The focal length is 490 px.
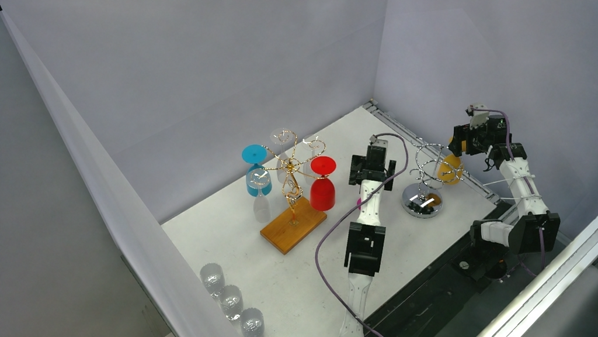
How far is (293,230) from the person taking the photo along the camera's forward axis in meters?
1.669

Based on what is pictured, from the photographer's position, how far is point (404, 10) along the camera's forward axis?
1.760 m

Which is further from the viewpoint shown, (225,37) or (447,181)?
(447,181)

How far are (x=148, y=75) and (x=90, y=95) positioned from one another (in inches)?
6.17

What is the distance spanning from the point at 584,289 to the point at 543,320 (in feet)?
0.633

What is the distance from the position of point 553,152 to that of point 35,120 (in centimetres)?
151.2

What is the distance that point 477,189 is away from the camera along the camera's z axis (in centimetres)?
182.9

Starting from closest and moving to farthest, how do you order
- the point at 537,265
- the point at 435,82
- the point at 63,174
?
1. the point at 63,174
2. the point at 537,265
3. the point at 435,82

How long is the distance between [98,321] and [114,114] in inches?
36.25

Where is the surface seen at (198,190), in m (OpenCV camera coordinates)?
(-0.358, 0.078, 1.743)

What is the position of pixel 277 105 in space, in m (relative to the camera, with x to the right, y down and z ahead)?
(-0.078, -0.226, 1.738)

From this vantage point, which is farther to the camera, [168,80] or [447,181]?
[447,181]

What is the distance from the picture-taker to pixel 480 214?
1.736 metres

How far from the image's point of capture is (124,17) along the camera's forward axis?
1.141m

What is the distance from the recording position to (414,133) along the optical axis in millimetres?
2065

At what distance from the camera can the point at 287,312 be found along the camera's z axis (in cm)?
149.8

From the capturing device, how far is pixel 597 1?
124.4 centimetres
